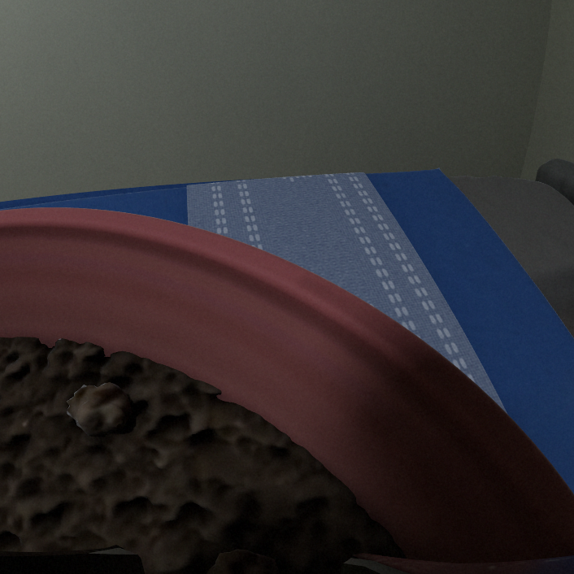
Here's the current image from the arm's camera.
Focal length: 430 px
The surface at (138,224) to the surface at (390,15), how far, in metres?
roughly 1.488 meters
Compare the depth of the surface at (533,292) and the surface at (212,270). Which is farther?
the surface at (533,292)
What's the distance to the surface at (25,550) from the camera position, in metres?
roughly 0.094 meters
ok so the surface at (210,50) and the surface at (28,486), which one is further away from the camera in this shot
the surface at (210,50)
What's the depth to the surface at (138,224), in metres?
roughly 0.127 meters
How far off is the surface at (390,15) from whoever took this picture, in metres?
roughly 1.236 meters
